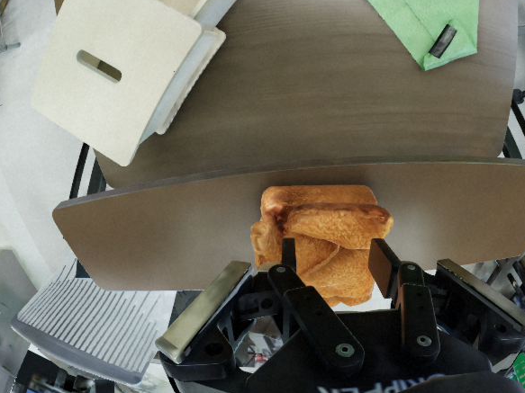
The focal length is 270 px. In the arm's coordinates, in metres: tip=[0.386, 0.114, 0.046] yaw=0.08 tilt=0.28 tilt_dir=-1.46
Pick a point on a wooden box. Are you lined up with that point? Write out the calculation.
Wooden box: pixel (139, 82)
Spot straight below the gripper: (326, 225)
Error right in the image ≈ -0.153 m
Error up in the image ≈ 0.100 m
Image right, in the arm's axes = (cos(yaw), sin(yaw)) = (cos(0.08), sin(0.08)) = (0.997, 0.080)
Image up, in the arm's axes = (-sin(yaw), cos(yaw)) = (-0.080, 0.997)
Move = error right × image right + error up × image up = -0.153 × (0.997, 0.080) + 0.100 × (-0.080, 0.997) = (-0.161, 0.087) m
Goal = tip + move = (0.386, 0.114) + (-0.161, 0.087) = (0.225, 0.201) m
Distance to move = √((-0.161)² + 0.087²) = 0.183 m
Lined up (within 0.02 m)? 0.183 ≥ 0.02, so no
